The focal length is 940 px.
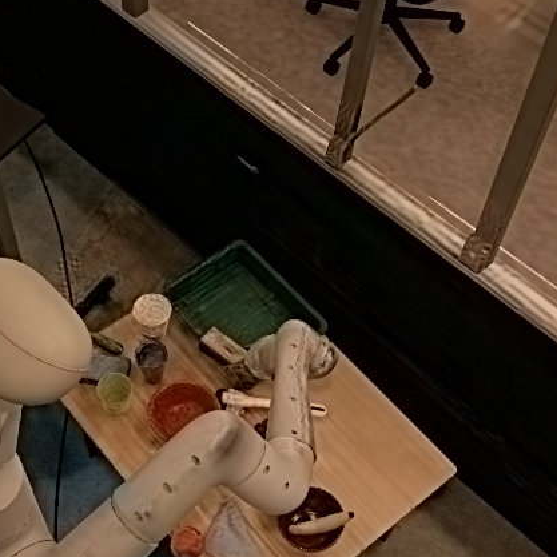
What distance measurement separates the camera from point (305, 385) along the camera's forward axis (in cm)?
175.4

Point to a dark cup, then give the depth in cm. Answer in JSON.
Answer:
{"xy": [155, 350], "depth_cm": 216.8}

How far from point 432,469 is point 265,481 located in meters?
0.718

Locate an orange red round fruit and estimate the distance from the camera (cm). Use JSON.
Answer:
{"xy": [183, 541], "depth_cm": 191.5}

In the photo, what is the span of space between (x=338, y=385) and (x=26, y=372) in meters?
1.181

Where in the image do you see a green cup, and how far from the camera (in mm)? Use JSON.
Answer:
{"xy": [108, 393], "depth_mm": 2151}

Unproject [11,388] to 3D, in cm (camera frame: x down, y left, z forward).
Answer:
(13.7, 33.5, 116.2)

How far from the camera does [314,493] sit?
6.603 feet

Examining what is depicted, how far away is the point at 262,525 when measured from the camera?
201.9 cm

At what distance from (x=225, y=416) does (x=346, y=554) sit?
0.653 m

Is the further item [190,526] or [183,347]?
[183,347]

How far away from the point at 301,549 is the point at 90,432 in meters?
0.552

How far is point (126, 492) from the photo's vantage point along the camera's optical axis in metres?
1.501

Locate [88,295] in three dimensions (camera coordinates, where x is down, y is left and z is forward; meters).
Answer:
(0.051, 0.560, 2.754)

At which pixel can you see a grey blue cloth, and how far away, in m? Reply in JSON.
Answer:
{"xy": [235, 546], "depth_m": 1.975}

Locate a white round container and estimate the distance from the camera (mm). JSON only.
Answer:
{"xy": [154, 305], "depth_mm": 2240}

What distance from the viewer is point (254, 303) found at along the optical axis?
92.22 inches

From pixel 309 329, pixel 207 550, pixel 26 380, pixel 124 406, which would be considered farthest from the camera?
pixel 124 406

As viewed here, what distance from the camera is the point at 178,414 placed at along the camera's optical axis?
7.047 ft

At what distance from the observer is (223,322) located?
7.559 ft

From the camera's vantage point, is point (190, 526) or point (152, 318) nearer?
point (190, 526)

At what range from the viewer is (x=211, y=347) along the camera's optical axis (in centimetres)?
210.2
